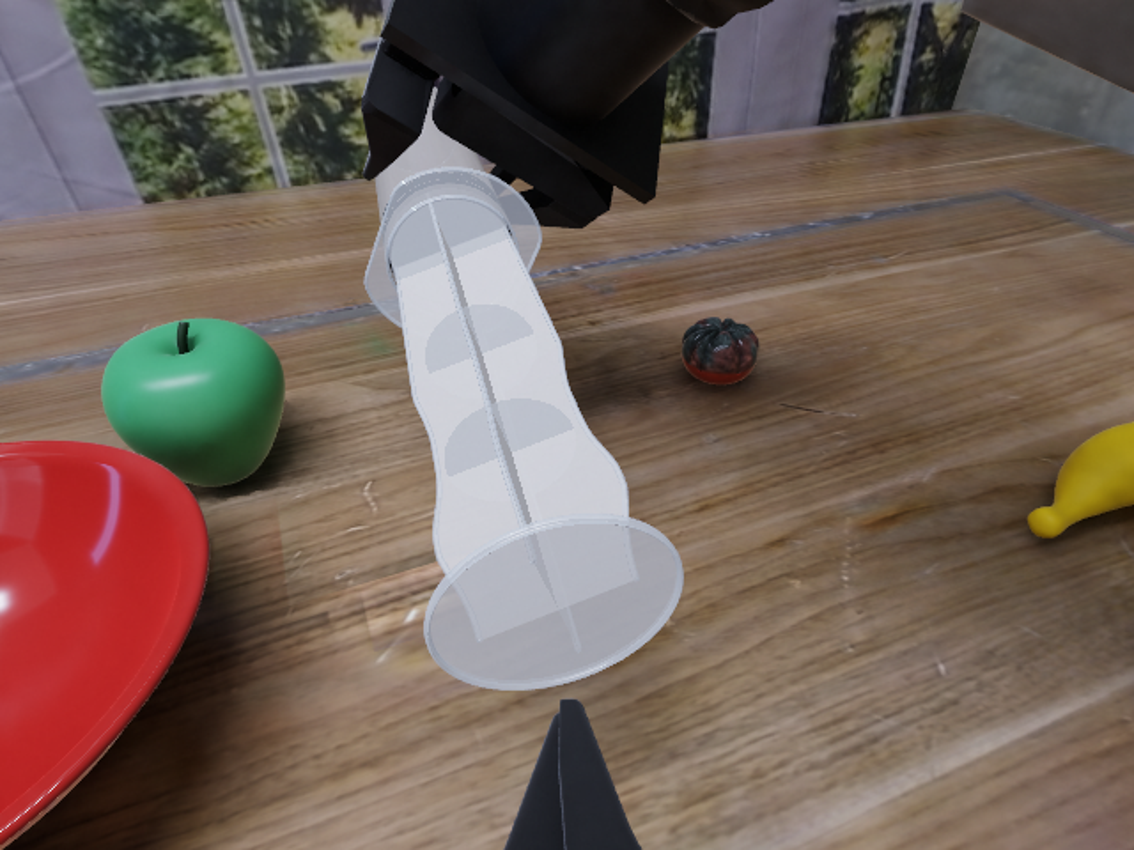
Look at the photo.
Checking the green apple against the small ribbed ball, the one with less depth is the green apple.
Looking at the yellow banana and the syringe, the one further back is the yellow banana.
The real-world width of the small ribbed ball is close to 3.9 cm.
